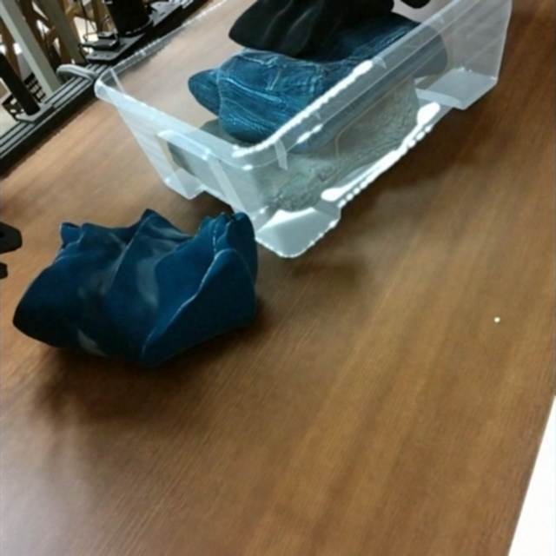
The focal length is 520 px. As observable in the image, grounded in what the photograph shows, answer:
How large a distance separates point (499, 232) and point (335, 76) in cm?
20.8

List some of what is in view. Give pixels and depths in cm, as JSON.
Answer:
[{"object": "blue folded garment", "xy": [193, 295], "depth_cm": 42.4}]

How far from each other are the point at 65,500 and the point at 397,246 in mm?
345

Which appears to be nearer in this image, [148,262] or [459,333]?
[459,333]

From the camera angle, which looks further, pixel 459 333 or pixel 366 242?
pixel 366 242

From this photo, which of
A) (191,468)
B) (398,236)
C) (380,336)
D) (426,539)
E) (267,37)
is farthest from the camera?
(267,37)

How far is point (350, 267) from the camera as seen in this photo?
479mm

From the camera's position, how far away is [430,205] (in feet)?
1.659

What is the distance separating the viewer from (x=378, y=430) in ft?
1.222

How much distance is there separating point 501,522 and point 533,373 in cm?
10.8

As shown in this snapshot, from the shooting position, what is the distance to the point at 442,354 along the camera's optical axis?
0.399 m

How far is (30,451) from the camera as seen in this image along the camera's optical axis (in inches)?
17.03

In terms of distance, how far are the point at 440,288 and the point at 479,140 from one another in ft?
0.669

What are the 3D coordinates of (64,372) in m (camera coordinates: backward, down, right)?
(-0.480, 0.086, -0.195)

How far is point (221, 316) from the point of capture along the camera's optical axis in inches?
16.97

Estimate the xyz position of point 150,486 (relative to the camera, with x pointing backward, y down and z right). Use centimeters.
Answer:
(-38.7, 15.3, -9.4)

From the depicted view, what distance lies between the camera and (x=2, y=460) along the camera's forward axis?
434 mm

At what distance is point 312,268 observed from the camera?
1.604 ft
